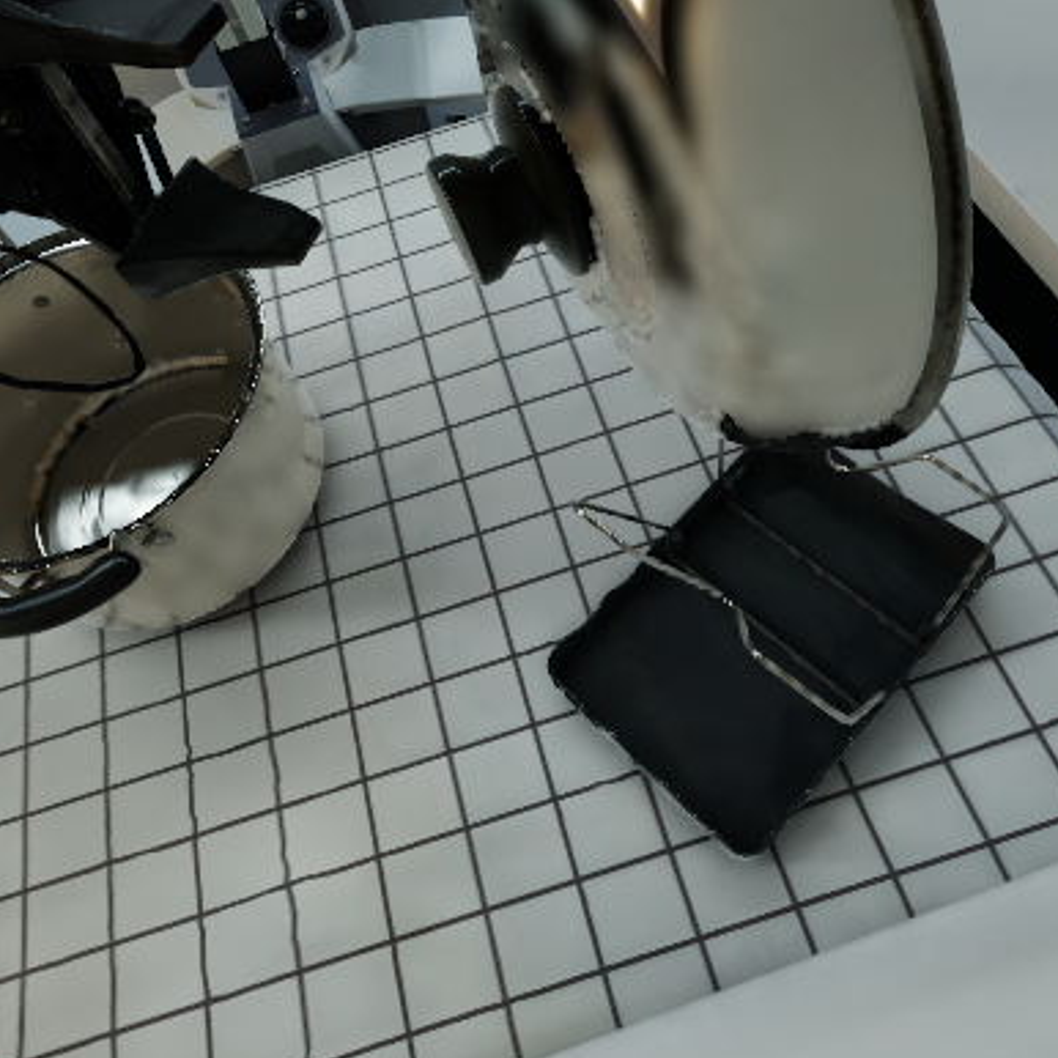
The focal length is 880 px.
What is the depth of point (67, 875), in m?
0.467
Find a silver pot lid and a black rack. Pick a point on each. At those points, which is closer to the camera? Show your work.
Silver pot lid: at (777, 253), depth ≈ 17.0 cm
Black rack: at (727, 587), depth ≈ 48.6 cm
Depths: 17.0 < 48.6
Closer: silver pot lid
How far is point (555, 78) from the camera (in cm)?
19.7
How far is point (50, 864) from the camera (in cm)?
47.1
